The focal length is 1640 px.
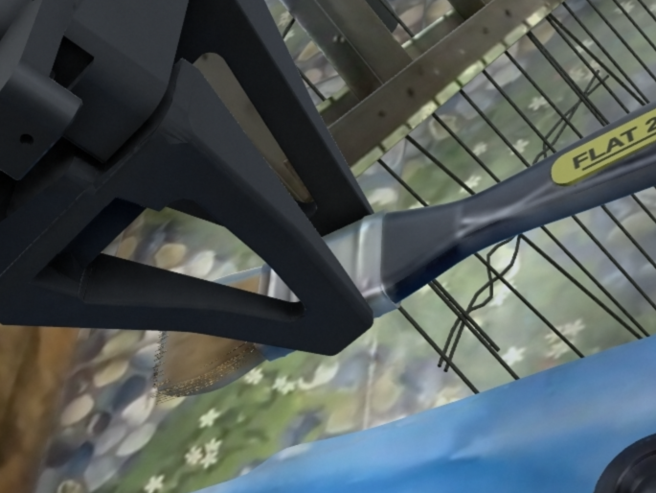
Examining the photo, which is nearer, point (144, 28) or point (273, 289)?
point (144, 28)

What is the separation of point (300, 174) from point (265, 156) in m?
0.71

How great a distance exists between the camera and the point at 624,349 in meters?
0.43

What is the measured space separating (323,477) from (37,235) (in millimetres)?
171

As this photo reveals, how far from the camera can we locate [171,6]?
1.047ft

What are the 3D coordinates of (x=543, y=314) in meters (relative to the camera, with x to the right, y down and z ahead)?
(0.201, 0.063, 1.532)

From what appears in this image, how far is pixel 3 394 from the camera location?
1787 millimetres

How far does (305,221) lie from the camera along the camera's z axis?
1.098 ft

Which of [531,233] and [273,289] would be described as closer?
[273,289]

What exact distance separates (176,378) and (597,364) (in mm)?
123

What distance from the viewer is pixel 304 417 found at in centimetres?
161.2

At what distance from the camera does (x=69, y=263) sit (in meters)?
0.33

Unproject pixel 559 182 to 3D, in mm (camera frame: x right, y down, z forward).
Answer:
(47, -13, 335)

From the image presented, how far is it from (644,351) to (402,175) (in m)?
1.40

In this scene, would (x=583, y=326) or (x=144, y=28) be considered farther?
(x=583, y=326)

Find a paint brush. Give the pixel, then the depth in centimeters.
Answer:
(620, 148), 33.1 centimeters

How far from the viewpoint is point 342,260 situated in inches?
14.29

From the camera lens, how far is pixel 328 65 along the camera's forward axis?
6.897ft
